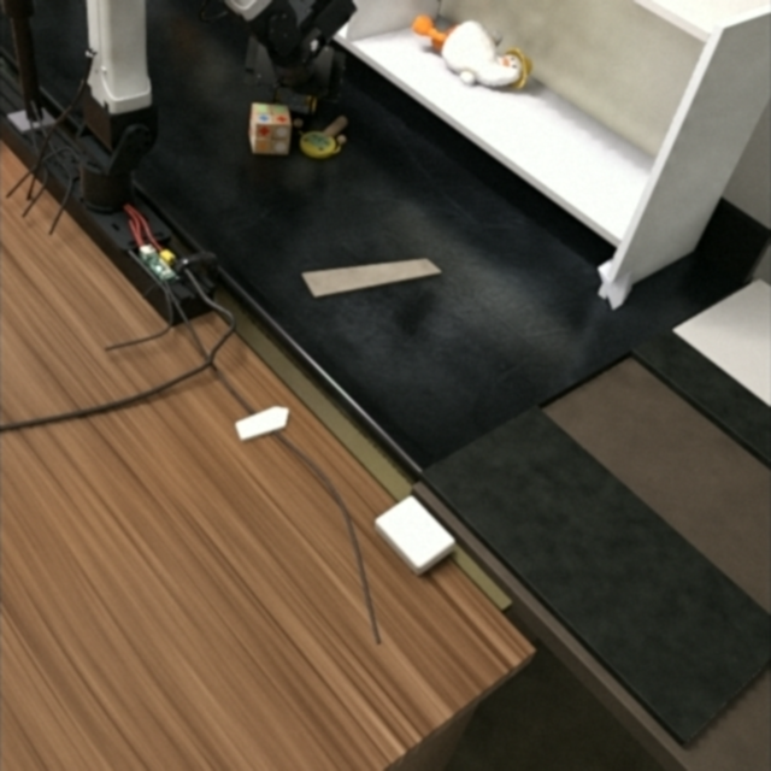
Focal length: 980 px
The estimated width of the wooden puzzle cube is 0.2 feet.
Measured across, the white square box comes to 0.2 feet.
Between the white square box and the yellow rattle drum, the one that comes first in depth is the white square box.
